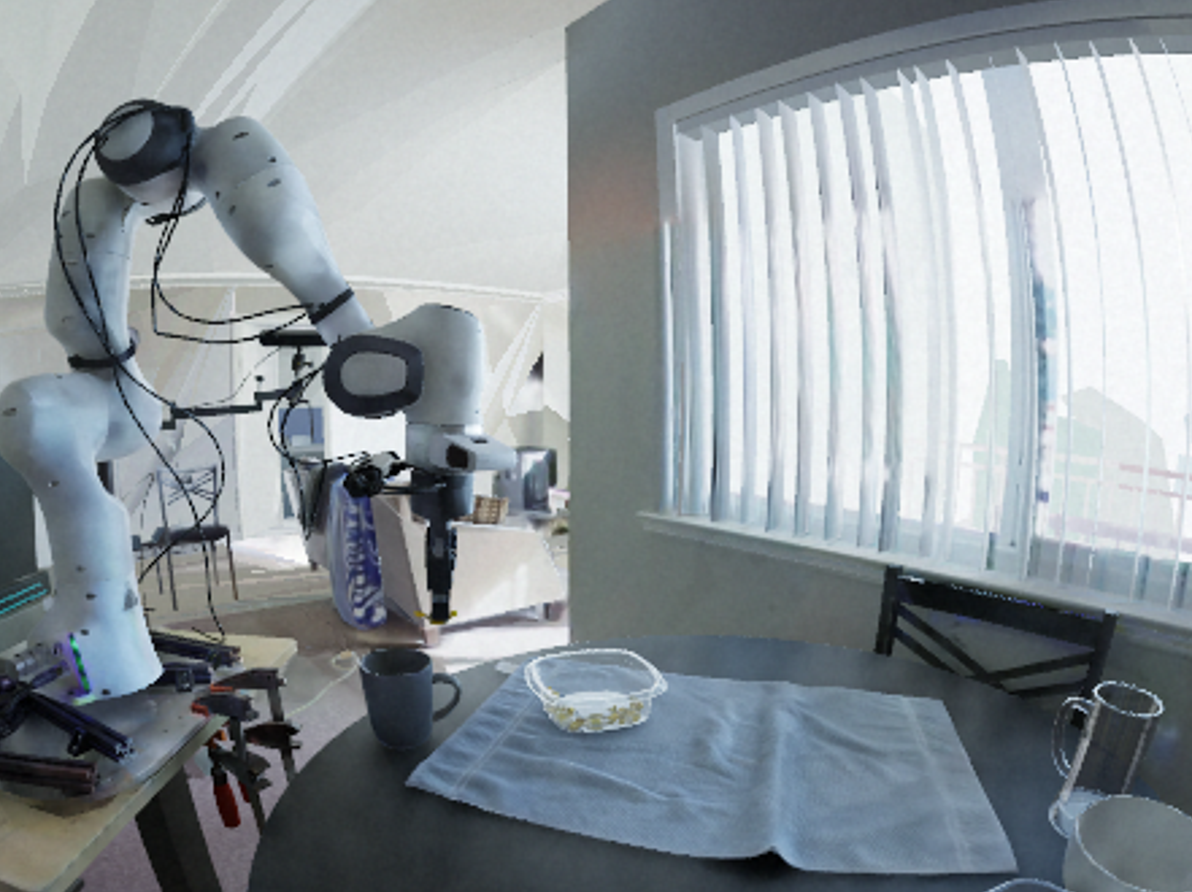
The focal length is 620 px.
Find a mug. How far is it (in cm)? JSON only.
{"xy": [412, 679], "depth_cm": 68.7}
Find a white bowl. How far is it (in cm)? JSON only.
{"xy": [1150, 874], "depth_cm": 31.9}
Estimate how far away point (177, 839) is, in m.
0.671
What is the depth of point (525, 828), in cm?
56.8
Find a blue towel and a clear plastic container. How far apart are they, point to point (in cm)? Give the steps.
Blue towel: at (855, 814), depth ≈ 54.7 cm
Clear plastic container: at (606, 679), depth ≈ 89.0 cm
Gap across the image ≈ 24.8 cm
Depth gap = 89.0 − 54.7 = 34.3 cm
Distance = √(gap across the image² + depth gap²) = √(24.8² + 34.3²) = 42.3 cm
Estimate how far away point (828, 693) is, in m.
0.831
